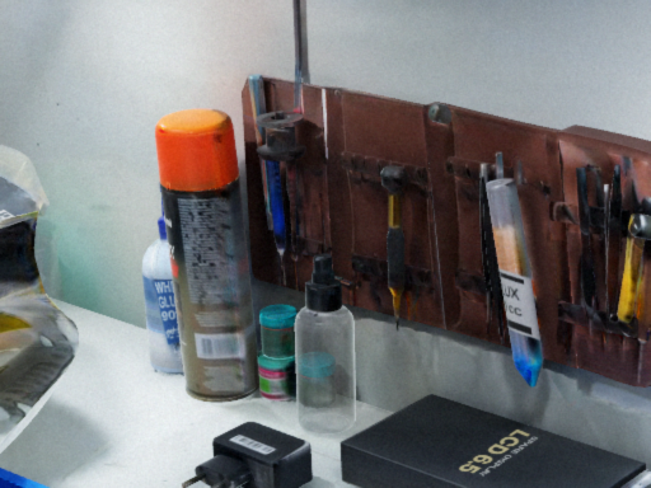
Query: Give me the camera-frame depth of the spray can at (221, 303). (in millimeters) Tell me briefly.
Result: Depth: 1131 millimeters.
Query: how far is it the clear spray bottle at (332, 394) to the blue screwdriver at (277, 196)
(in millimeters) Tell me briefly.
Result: Roughly 144 millimeters in a straight line.
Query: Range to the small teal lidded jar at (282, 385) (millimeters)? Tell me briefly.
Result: 1149 millimeters from the camera.
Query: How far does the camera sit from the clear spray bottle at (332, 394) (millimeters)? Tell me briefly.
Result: Approximately 1088 millimeters.
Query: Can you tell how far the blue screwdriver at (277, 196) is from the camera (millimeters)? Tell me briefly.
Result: The depth is 1122 millimeters.
